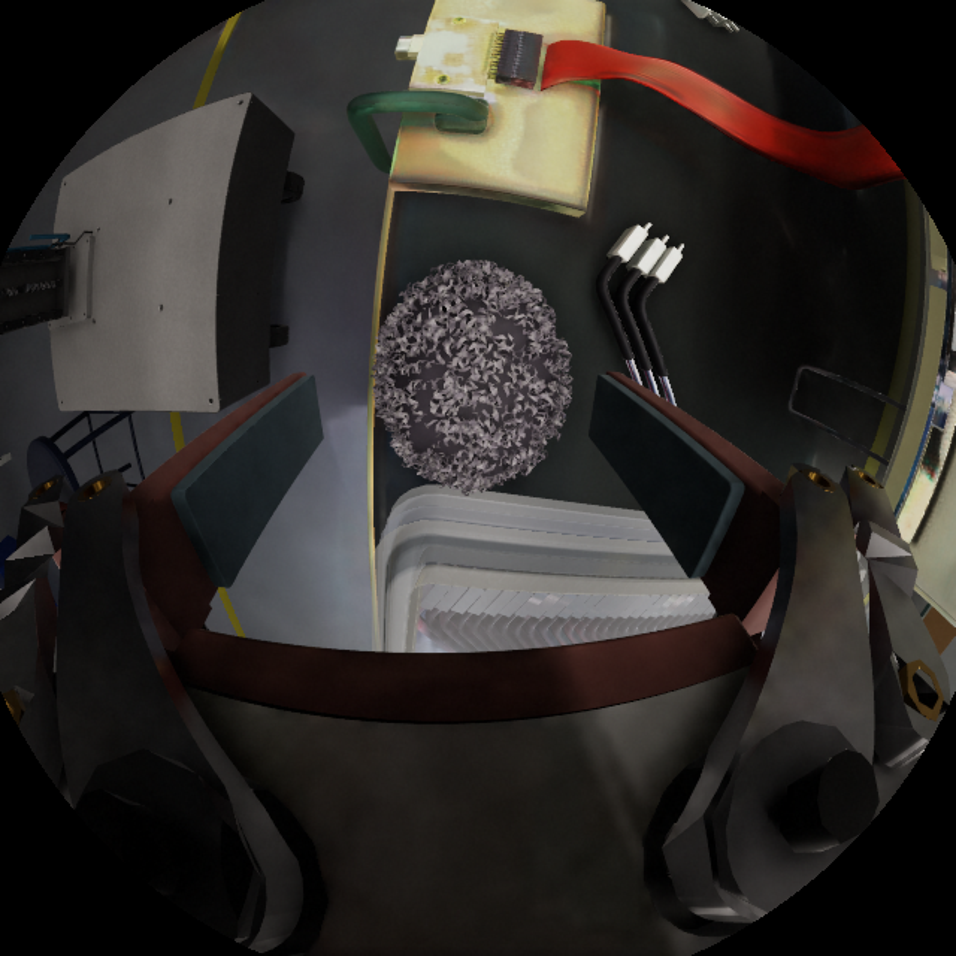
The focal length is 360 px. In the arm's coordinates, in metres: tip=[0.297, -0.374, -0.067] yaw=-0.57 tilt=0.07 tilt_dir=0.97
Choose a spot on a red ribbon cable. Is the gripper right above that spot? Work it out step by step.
Red ribbon cable: pixel (553, 76)
Where the gripper would land: (455, 382)
Error right in the image ≈ 0.036 m
Error up in the image ≈ 0.135 m
Image right, in the arm's axes = (cos(yaw), sin(yaw)) = (cos(-0.57), sin(-0.57)) = (0.842, -0.540)
Image up, in the arm's axes = (-sin(yaw), cos(yaw)) = (0.540, 0.842)
Move = error right × image right + error up × image up = 0.036 × (0.842, -0.540) + 0.135 × (0.540, 0.842) = (0.103, 0.094) m
Goal = tip + move = (0.297, -0.374) + (0.103, 0.094) = (0.400, -0.280) m
Distance to move = √(0.103² + 0.094²) = 0.139 m
Lined up (within 0.02 m)? 0.139 ≥ 0.02, so no
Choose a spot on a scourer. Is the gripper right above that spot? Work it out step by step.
Scourer: pixel (465, 336)
Where the gripper would land: (455, 382)
Error right in the image ≈ 0.003 m
Error up in the image ≈ 0.015 m
Image right, in the arm's axes = (cos(yaw), sin(yaw)) = (cos(-0.57), sin(-0.57)) = (0.842, -0.540)
Image up, in the arm's axes = (-sin(yaw), cos(yaw)) = (0.540, 0.842)
Move = error right × image right + error up × image up = 0.003 × (0.842, -0.540) + 0.015 × (0.540, 0.842) = (0.011, 0.011) m
Goal = tip + move = (0.297, -0.374) + (0.011, 0.011) = (0.308, -0.363) m
Distance to move = √(0.011² + 0.011²) = 0.016 m
Lined up (within 0.02 m)? 0.016 < 0.02, so yes
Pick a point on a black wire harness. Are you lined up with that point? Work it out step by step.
Black wire harness: pixel (656, 275)
Where the gripper would land: (455, 382)
Error right in the image ≈ 0.084 m
Error up in the image ≈ 0.048 m
Image right, in the arm's axes = (cos(yaw), sin(yaw)) = (cos(-0.57), sin(-0.57)) = (0.842, -0.540)
Image up, in the arm's axes = (-sin(yaw), cos(yaw)) = (0.540, 0.842)
Move = error right × image right + error up × image up = 0.084 × (0.842, -0.540) + 0.048 × (0.540, 0.842) = (0.097, -0.005) m
Goal = tip + move = (0.297, -0.374) + (0.097, -0.005) = (0.394, -0.379) m
Distance to move = √(0.097² + (-0.005)²) = 0.097 m
Lined up (within 0.02 m)? 0.097 ≥ 0.02, so no
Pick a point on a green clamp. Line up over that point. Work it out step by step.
Green clamp: pixel (451, 117)
Where the gripper would land: (455, 382)
Error right in the image ≈ -0.004 m
Error up in the image ≈ 0.106 m
Image right, in the arm's axes = (cos(yaw), sin(yaw)) = (cos(-0.57), sin(-0.57)) = (0.842, -0.540)
Image up, in the arm's axes = (-sin(yaw), cos(yaw)) = (0.540, 0.842)
Move = error right × image right + error up × image up = -0.004 × (0.842, -0.540) + 0.106 × (0.540, 0.842) = (0.054, 0.091) m
Goal = tip + move = (0.297, -0.374) + (0.054, 0.091) = (0.351, -0.283) m
Distance to move = √(0.054² + 0.091²) = 0.106 m
Already lined up (within 0.02 m)? 0.106 ≥ 0.02, so no
